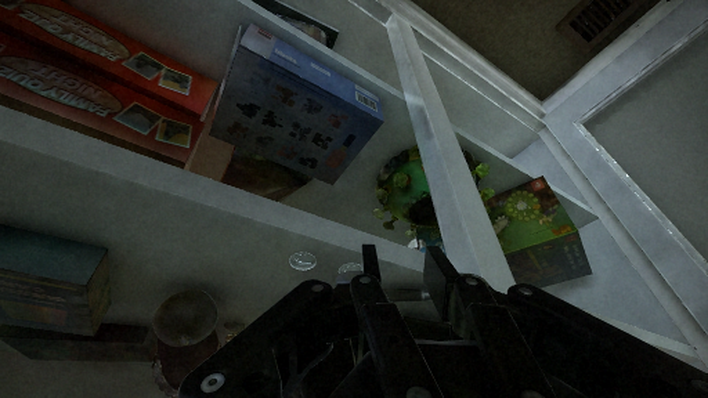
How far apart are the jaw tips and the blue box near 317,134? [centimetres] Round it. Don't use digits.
Twenty-eight centimetres
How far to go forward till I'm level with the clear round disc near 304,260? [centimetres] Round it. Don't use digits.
Four centimetres
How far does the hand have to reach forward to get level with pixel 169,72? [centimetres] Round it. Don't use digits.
Twenty-five centimetres
